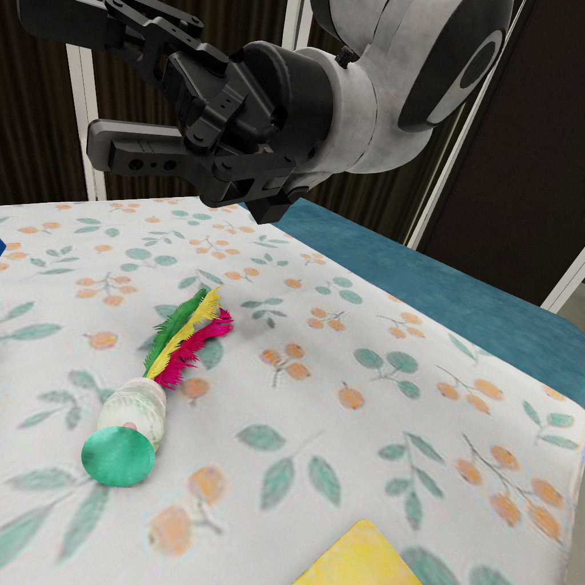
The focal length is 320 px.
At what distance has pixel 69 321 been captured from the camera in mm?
291

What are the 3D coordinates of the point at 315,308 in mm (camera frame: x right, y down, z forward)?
(28, 19, 390)

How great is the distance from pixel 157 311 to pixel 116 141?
8.62 inches

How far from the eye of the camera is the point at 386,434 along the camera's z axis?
0.253 metres

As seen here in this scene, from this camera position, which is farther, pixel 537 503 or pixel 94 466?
pixel 537 503

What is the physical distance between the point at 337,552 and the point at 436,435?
5.60 inches

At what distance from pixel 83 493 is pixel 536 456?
330 millimetres

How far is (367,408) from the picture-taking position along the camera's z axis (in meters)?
0.272

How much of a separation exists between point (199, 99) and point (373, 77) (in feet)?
0.514

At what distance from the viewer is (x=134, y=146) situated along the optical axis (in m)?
0.139

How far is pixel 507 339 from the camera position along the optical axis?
0.417 metres

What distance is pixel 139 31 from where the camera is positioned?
18.2 centimetres

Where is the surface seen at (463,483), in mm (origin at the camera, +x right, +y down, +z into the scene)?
(123, 137, 230)

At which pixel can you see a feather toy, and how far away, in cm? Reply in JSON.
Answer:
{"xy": [128, 411], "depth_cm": 19.3}

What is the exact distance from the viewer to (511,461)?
25.4 cm

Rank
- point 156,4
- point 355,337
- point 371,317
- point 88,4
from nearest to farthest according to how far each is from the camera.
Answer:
point 88,4 < point 156,4 < point 355,337 < point 371,317

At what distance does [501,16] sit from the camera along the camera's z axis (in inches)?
8.72

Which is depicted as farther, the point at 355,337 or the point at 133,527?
the point at 355,337
